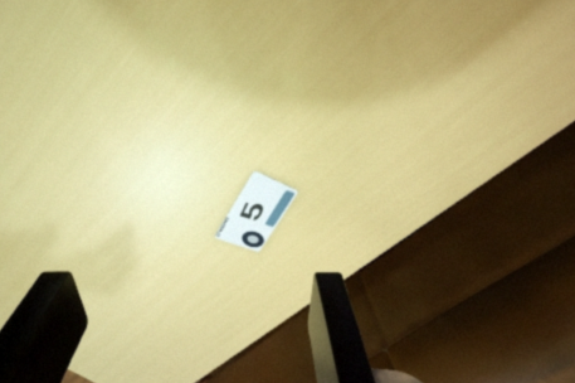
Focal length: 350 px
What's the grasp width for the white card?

4.9 cm

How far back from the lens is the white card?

35.6 cm

